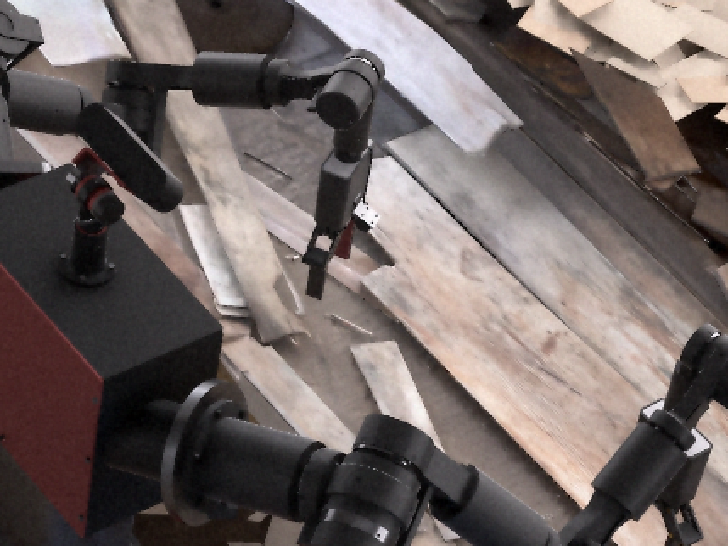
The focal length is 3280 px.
Q1. How far is the large brown scrap at 667,155 from where the picture was taken, in m? Tell me briefly.
A1. 4.67m.

Q2. What is the distance between the camera and pixel 308,229, in m? Answer in a sentence.
A2. That's 4.57m.

Q3. Pixel 674,467 is how far from the camera, in m? Tell me briefly.
A3. Somewhere near 3.84m.

Q4. need distance pixel 394,33 to the large brown scrap at 667,155
Measure in m. Answer in a sentence.
A4. It comes to 0.46m.

Q5. Distance of pixel 308,229 relative to pixel 674,467, in m? Tell me briefly.
A5. Around 0.90m, point to point.

Q6. Does the camera see pixel 384,375 at a greater distance than pixel 168,416?
A6. Yes.

Q7. What's the z-distance of pixel 190,16 from the camera, in m? Answer in a sentence.
A7. Pixel 190,16 sits about 4.83m away.

Q8. What depth does the camera see pixel 394,33 at, in m? Tell me briefly.
A8. Looks like 4.83m.

